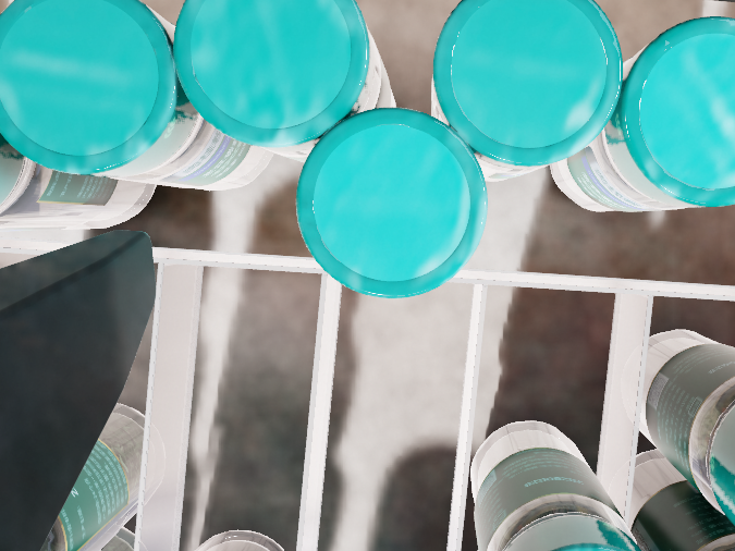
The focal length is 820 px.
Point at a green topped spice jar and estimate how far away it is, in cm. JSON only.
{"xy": [389, 181], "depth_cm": 17.6}
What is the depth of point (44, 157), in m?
0.17
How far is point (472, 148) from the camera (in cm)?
18.0
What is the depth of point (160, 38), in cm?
17.4
